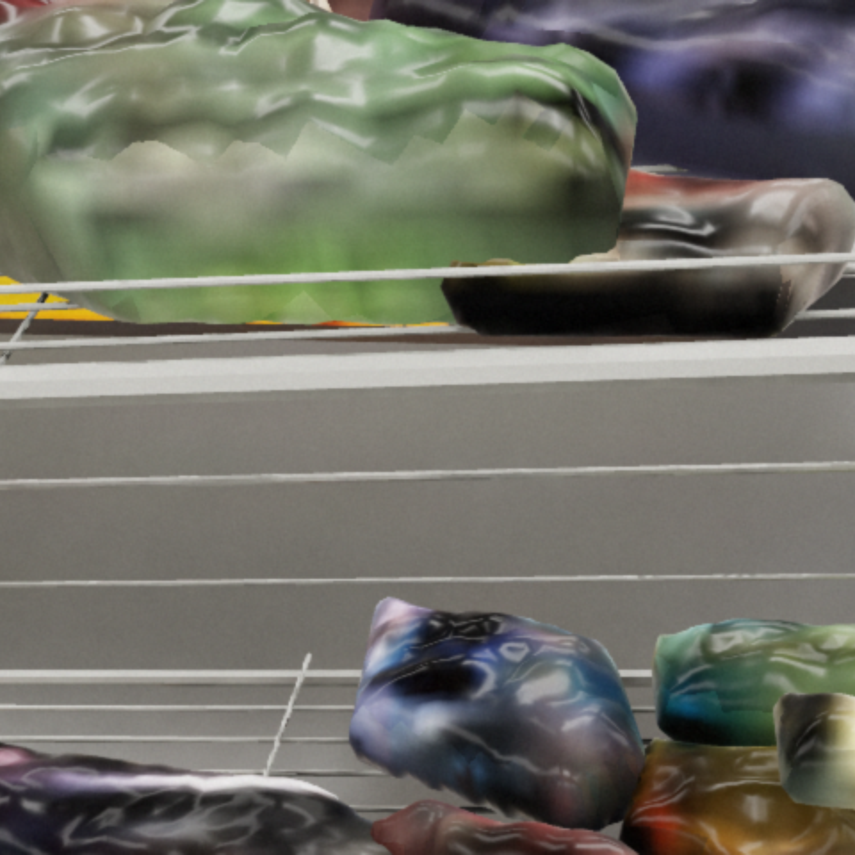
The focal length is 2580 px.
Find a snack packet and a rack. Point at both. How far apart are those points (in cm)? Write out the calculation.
Snack packet: pixel (510, 704), depth ~ 84.6 cm
Rack: pixel (672, 358), depth ~ 58.8 cm
Difference across the image ~ 10.9 cm
Depth difference = 84.6 - 58.8 = 25.8 cm
Straight-line distance = sqrt(difference across the image**2 + depth difference**2) = sqrt(10.9**2 + 25.8**2) = 28.0 cm
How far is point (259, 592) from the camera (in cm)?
176.4
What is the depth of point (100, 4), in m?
0.674
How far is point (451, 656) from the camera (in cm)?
86.5
